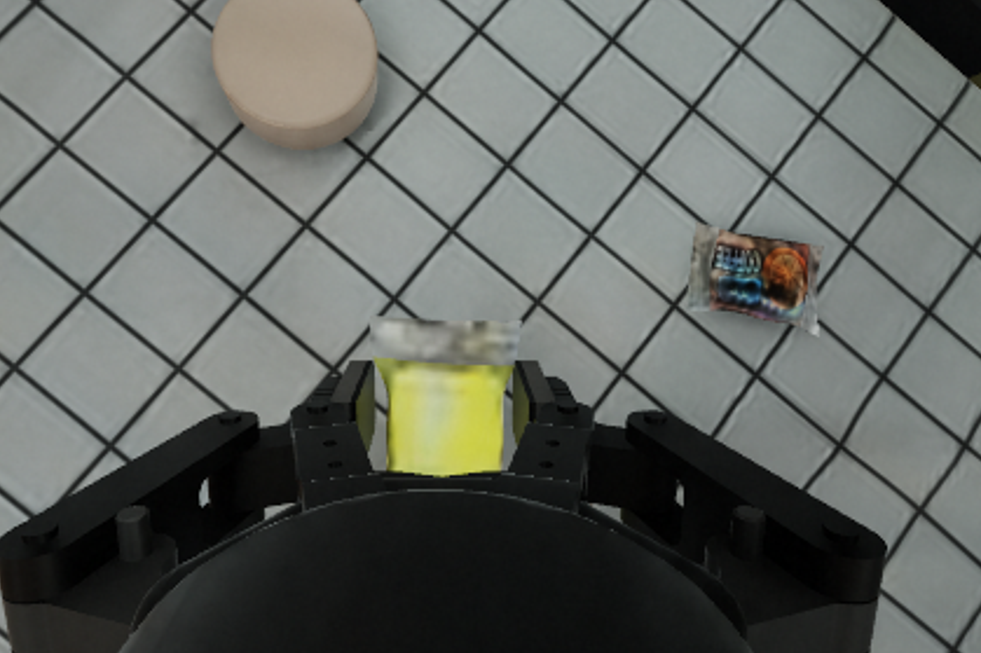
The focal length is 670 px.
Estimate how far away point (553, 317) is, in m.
0.28
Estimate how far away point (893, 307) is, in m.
0.30
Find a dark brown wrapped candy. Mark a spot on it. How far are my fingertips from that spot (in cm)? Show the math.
Where the fingertips would meet: pixel (443, 399), depth ~ 19.2 cm
Dark brown wrapped candy: pixel (736, 282), depth ~ 28.7 cm
Forward = object depth - fingertip depth = 28.7 - 19.2 = 9.5 cm
Right of the fingertips ~ 12.6 cm
Down from the fingertips ~ -3.8 cm
Total distance = sqrt(forward**2 + right**2 + down**2) = sqrt(9.5**2 + 12.6**2 + (-3.8)**2) = 16.2 cm
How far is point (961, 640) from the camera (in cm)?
29.2
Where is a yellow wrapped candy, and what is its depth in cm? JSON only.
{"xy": [450, 359], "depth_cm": 19.2}
